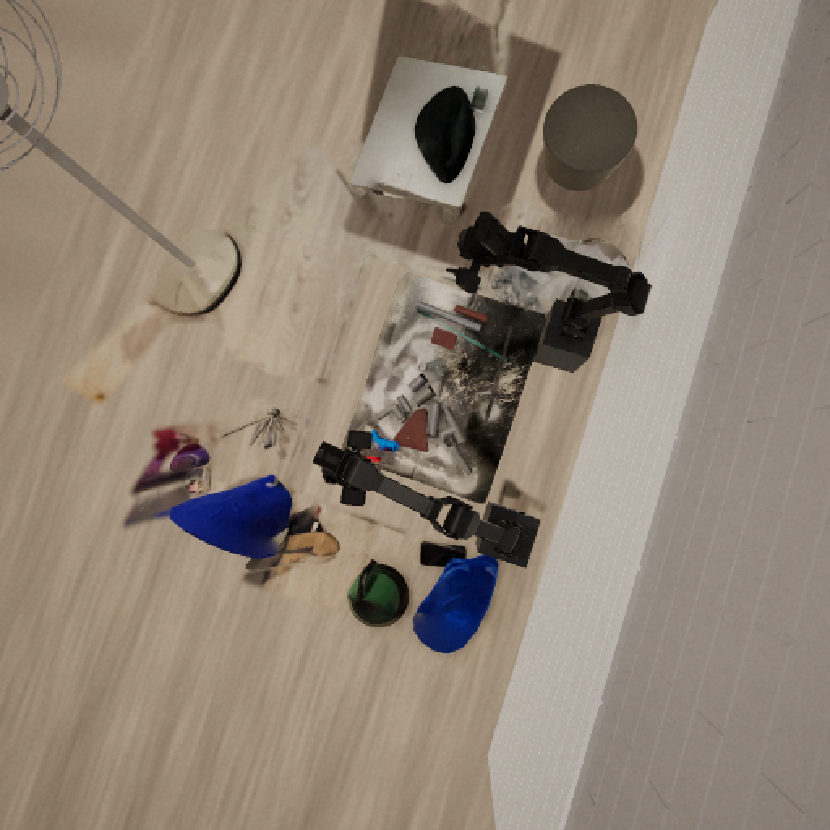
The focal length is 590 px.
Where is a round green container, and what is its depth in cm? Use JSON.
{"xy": [389, 598], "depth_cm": 187.1}
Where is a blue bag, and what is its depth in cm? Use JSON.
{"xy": [258, 527], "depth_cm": 187.0}
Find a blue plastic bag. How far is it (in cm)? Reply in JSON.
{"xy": [436, 615], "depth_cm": 182.5}
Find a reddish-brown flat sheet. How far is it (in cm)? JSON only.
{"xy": [417, 420], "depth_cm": 170.3}
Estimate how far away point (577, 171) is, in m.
1.837
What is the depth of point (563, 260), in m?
1.259
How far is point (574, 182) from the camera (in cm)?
193.0
